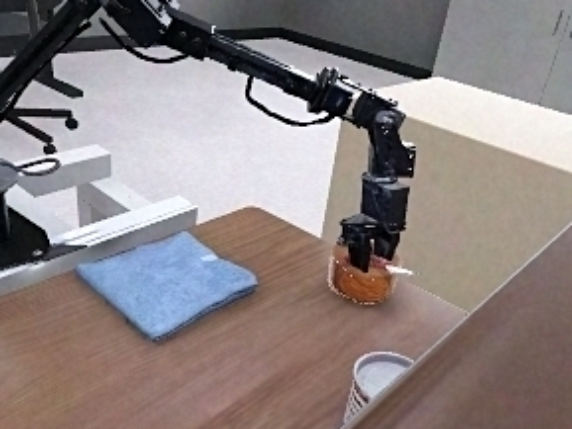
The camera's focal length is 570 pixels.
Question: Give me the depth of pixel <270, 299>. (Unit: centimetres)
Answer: The estimated depth of pixel <270, 299> from the camera is 63 cm.

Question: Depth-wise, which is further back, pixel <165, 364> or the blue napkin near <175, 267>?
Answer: Comparing the blue napkin near <175, 267> and pixel <165, 364>, the more distant object is the blue napkin near <175, 267>.

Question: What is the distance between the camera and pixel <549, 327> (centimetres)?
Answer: From the lens, pixel <549, 327> is about 46 cm away.

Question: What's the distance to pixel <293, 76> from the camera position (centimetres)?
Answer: Pixel <293, 76> sits 57 cm from the camera.

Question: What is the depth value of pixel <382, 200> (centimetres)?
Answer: The z-distance from the camera to pixel <382, 200> is 61 cm.

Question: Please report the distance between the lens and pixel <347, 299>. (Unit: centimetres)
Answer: The range from the camera to pixel <347, 299> is 65 cm.

